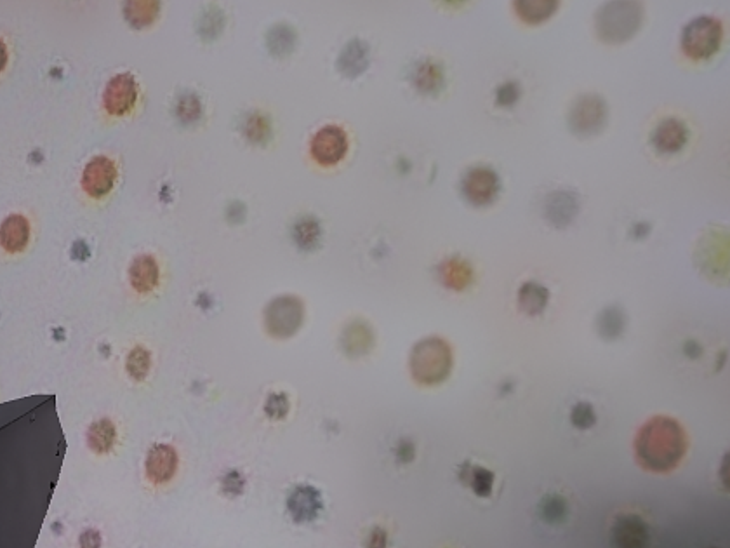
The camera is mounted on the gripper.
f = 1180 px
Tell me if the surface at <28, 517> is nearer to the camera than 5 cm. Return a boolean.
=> False
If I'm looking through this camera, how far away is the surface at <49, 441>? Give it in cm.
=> 8.0 cm
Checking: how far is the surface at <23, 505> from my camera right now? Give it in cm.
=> 7.3 cm
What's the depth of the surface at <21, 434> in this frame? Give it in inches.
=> 2.9 in
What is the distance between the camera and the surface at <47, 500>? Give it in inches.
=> 3.1 in
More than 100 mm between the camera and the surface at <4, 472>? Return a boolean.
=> False
